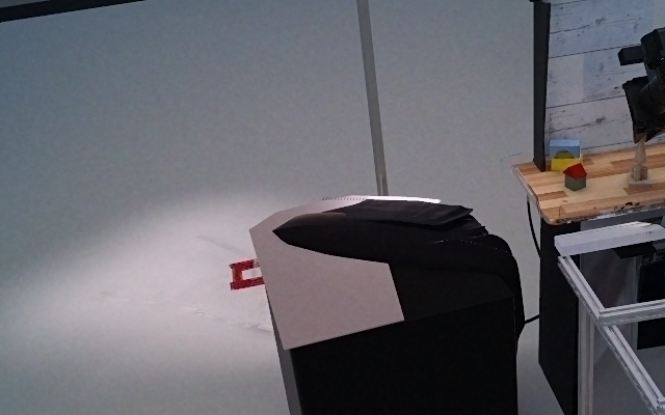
- Estimate the camera's range to the black jacket @ (457, 232). In m, please.
- 1.64 m
- Quick one: depth of the bridge block @ (574, 148), in m?
- 1.73 m
- What depth would a depth sensor at the camera report for pixel (610, 328), in m?
- 1.31 m
